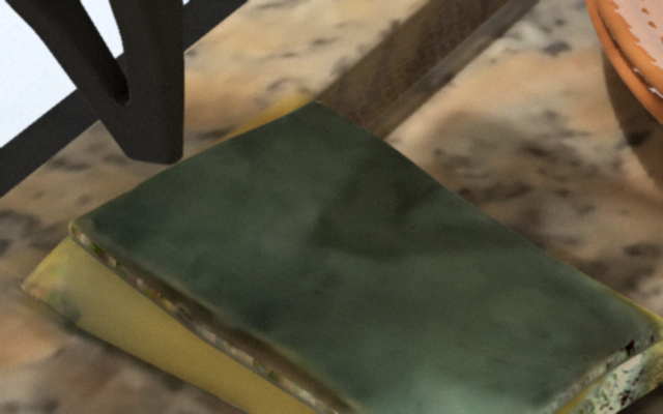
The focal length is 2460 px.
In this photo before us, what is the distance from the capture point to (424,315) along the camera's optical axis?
0.536 meters

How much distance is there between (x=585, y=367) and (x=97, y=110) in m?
0.117

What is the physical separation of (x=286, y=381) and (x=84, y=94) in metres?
0.073

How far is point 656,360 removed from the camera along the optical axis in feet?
1.785

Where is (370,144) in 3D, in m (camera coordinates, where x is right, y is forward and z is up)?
(0.009, 0.579, 0.015)

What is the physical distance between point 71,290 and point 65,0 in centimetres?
7.5

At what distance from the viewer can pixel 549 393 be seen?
1.705 ft

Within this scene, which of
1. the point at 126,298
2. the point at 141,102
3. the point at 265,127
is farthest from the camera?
the point at 265,127

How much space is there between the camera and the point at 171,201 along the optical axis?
555mm

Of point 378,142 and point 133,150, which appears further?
point 378,142

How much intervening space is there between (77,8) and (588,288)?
0.131m

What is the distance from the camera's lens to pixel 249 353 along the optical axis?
1.712ft

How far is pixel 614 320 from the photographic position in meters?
0.540

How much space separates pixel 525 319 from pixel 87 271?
0.321 feet

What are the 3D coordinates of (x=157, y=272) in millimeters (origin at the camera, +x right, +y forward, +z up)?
(-38, 539, -14)

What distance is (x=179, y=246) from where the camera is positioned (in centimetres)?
54.6

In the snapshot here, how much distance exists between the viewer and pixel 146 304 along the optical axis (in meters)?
0.539

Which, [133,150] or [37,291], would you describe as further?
[37,291]

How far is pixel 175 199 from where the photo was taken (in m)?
0.556

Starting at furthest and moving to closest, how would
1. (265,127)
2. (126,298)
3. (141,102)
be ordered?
(265,127) > (126,298) > (141,102)

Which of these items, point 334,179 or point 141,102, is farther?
point 334,179

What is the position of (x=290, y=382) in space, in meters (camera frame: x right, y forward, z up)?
(-0.009, 0.516, -0.037)
